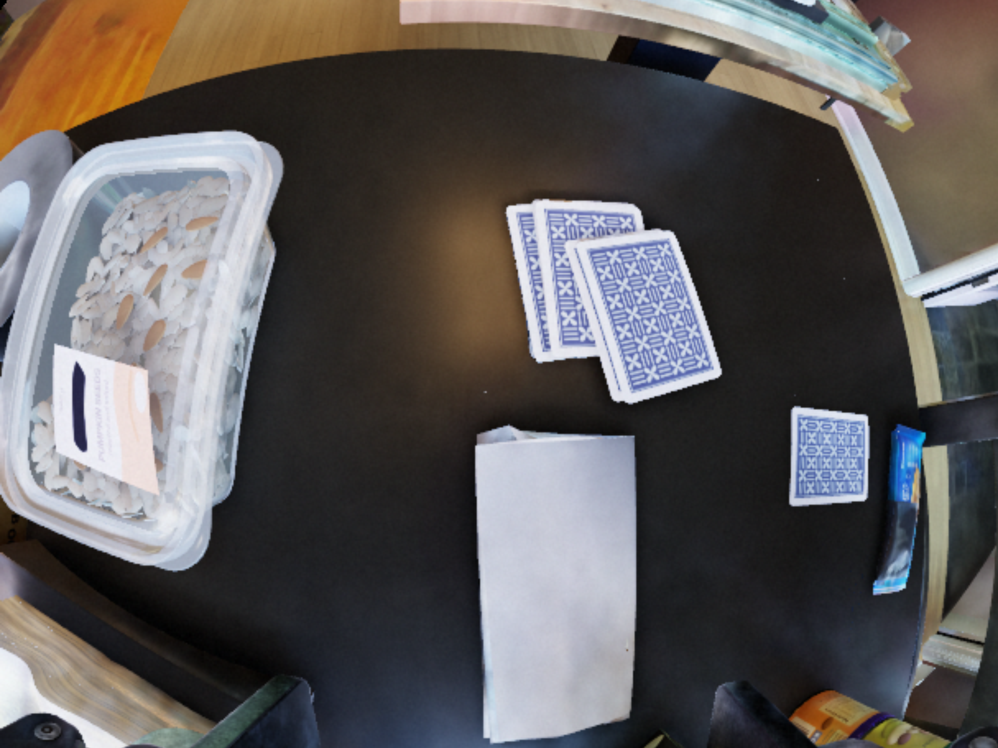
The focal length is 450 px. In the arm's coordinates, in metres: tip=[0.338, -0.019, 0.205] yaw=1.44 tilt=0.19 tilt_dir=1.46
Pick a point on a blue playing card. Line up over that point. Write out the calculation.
Blue playing card: at (824, 461)
Where the gripper would land: (471, 574)
Gap right in the image ≈ 0.231 m
Gap up in the image ≈ 0.048 m
Image right, in the arm's axes = (cos(yaw), sin(yaw)) = (cos(1.44), sin(1.44)) = (0.130, 0.991)
Image up, in the arm's axes = (-sin(yaw), cos(yaw)) = (-0.991, 0.130)
Move = gap right · image right + gap up · image up = 0.231 · (0.130, 0.991) + 0.048 · (-0.991, 0.130) = (-0.018, 0.235) m
Target = tip + move = (0.338, -0.019) + (-0.018, 0.235) = (0.320, 0.216) m
Length of the move = √((-0.018)² + 0.235²) = 0.236 m
Already lined up (within 0.02 m)? 0.236 ≥ 0.02, so no
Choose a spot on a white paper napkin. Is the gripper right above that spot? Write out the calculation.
White paper napkin: at (563, 632)
Where the gripper would land: (471, 574)
Gap right in the image ≈ 0.042 m
Gap up in the image ≈ -0.029 m
Image right, in the arm's axes = (cos(yaw), sin(yaw)) = (cos(1.44), sin(1.44)) = (0.130, 0.991)
Image up, in the arm's axes = (-sin(yaw), cos(yaw)) = (-0.991, 0.130)
Move = gap right · image right + gap up · image up = 0.042 · (0.130, 0.991) + (-0.029) · (-0.991, 0.130) = (0.034, 0.038) m
Target = tip + move = (0.338, -0.019) + (0.034, 0.038) = (0.372, 0.019) m
Length of the move = √(0.034² + 0.038²) = 0.051 m
Lined up (within 0.02 m)? 0.051 ≥ 0.02, so no
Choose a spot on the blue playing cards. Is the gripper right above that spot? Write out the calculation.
Blue playing cards: at (625, 285)
Where the gripper would land: (471, 574)
Gap right in the image ≈ 0.079 m
Gap up in the image ≈ 0.146 m
Image right, in the arm's axes = (cos(yaw), sin(yaw)) = (cos(1.44), sin(1.44)) = (0.130, 0.991)
Image up, in the arm's axes = (-sin(yaw), cos(yaw)) = (-0.991, 0.130)
Move = gap right · image right + gap up · image up = 0.079 · (0.130, 0.991) + 0.146 · (-0.991, 0.130) = (-0.134, 0.097) m
Target = tip + move = (0.338, -0.019) + (-0.134, 0.097) = (0.204, 0.078) m
Length of the move = √((-0.134)² + 0.097²) = 0.165 m
Lined up (within 0.02 m)? 0.165 ≥ 0.02, so no
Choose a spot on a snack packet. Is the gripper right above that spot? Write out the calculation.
Snack packet: at (901, 457)
Where the gripper would land: (471, 574)
Gap right in the image ≈ 0.322 m
Gap up in the image ≈ 0.043 m
Image right, in the arm's axes = (cos(yaw), sin(yaw)) = (cos(1.44), sin(1.44)) = (0.130, 0.991)
Image up, in the arm's axes = (-sin(yaw), cos(yaw)) = (-0.991, 0.130)
Move = gap right · image right + gap up · image up = 0.322 · (0.130, 0.991) + 0.043 · (-0.991, 0.130) = (-0.001, 0.325) m
Target = tip + move = (0.338, -0.019) + (-0.001, 0.325) = (0.337, 0.306) m
Length of the move = √((-0.001)² + 0.325²) = 0.325 m
Lined up (within 0.02 m)? 0.325 ≥ 0.02, so no
